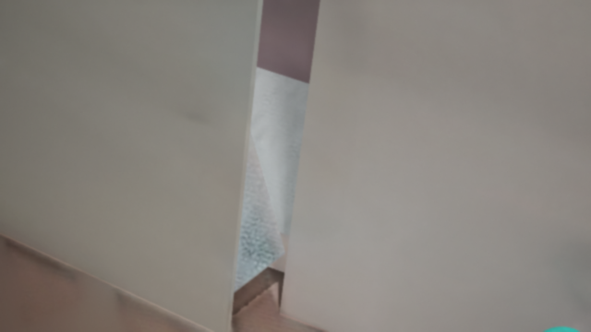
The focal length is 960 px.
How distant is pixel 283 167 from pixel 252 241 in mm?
62

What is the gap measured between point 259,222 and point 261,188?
2.6 cm

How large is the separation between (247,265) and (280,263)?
0.061 metres

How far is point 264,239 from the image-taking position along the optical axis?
0.631 metres

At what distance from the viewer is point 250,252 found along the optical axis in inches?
24.66

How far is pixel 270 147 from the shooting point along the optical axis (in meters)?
0.671

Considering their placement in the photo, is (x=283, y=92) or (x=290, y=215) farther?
(x=283, y=92)

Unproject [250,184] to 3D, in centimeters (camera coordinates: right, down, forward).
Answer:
(-3.0, 1.3, 65.2)

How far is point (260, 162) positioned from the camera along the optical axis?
0.665m

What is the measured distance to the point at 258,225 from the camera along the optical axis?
0.636 meters

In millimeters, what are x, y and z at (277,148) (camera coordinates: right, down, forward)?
(-13, -13, 671)

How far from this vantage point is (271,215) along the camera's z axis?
64.0 centimetres

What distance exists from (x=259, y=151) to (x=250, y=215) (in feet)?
0.171

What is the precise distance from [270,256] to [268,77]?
0.477 ft

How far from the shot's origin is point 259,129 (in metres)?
0.679

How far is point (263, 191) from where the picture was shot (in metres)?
0.650

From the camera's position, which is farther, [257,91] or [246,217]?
[257,91]

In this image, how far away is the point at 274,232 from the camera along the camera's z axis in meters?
0.634

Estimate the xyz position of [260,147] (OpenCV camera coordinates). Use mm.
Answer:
(-24, -13, 671)

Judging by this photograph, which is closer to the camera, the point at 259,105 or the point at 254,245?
the point at 254,245
